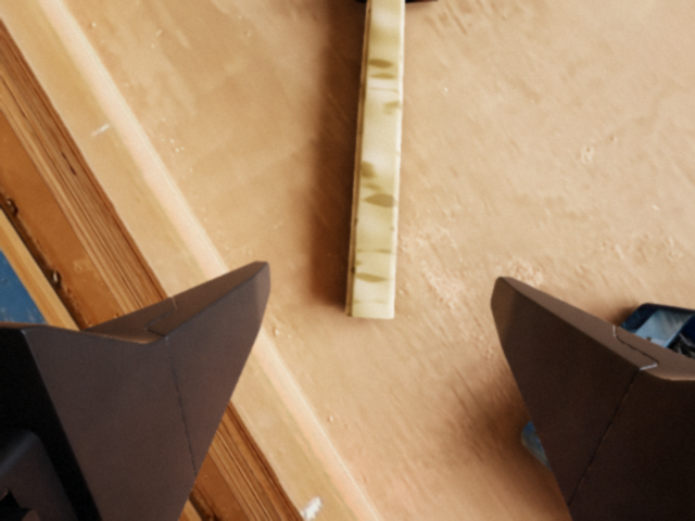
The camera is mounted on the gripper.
### Taking depth into account, what's the distance between the hammer at (379, 246) and the point at (611, 458)?
A: 3 centimeters B: 13 centimeters C: 6 centimeters
B

### The hammer at (379, 246) — depth?
A: 11 centimeters B: 18 centimeters
B

### please estimate depth for the point at (288, 384)
A: 13 centimeters B: 20 centimeters C: 9 centimeters
B

### Which is closer: the point at (611, 458), the point at (108, 113)?
A: the point at (108, 113) B: the point at (611, 458)
B

### Straight-line distance, the point at (190, 466) to the point at (396, 176)?
A: 33 centimeters B: 73 centimeters C: 15 centimeters D: 159 centimeters
C

### Looking at this photo, what's the depth of the point at (396, 176)?
A: 78 centimeters B: 38 centimeters C: 19 centimeters D: 9 centimeters
C

